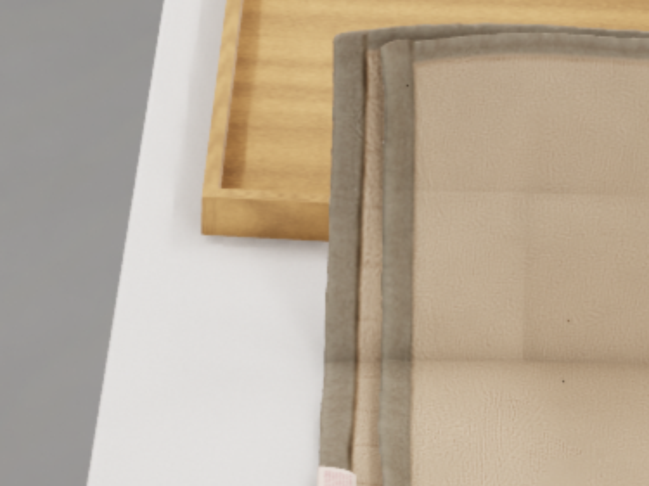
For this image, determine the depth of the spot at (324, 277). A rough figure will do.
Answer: 2.5 meters.
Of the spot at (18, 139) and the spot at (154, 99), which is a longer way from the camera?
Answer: The spot at (18, 139).
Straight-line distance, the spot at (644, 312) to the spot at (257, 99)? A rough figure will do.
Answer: 0.3 meters.
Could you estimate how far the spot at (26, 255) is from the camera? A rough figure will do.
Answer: 3.8 meters.
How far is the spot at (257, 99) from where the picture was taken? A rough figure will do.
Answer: 2.6 meters.
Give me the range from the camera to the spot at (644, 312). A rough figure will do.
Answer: 2.4 meters.
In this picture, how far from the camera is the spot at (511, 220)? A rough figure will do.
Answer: 2.4 meters.
